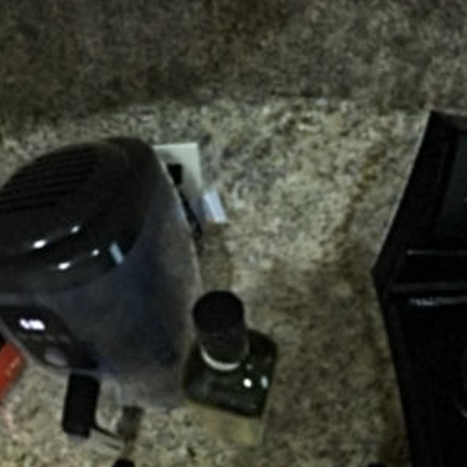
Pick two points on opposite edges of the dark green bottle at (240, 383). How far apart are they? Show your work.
Physical size ≈ 7.3 cm
Edge pixels: (181, 370), (273, 391)
Size in pixels = sqrt((273 - 181)^2 + (391 - 370)^2) = 94 px
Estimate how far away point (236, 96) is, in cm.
32.8
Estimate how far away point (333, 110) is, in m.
0.34
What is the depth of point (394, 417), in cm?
41.1
